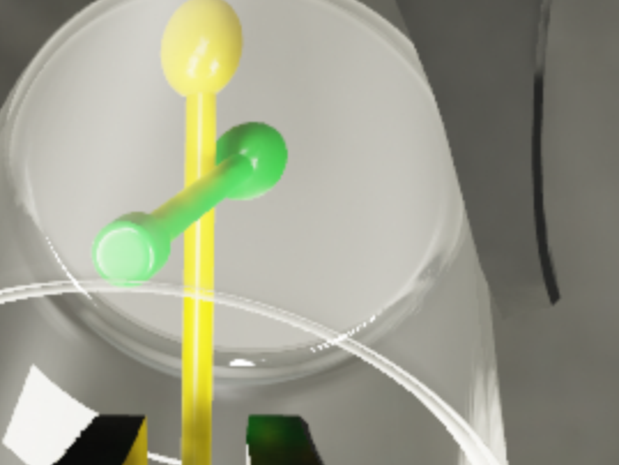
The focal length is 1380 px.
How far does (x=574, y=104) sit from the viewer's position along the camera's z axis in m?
0.207

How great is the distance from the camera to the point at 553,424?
237 mm

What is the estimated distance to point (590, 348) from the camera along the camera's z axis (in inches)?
9.01

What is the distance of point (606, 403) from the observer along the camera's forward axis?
23.4 cm

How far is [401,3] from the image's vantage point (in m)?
0.131

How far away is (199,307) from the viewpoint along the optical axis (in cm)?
18.2

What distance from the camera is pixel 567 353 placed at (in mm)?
230

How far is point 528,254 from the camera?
155 millimetres

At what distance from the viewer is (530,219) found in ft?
0.496
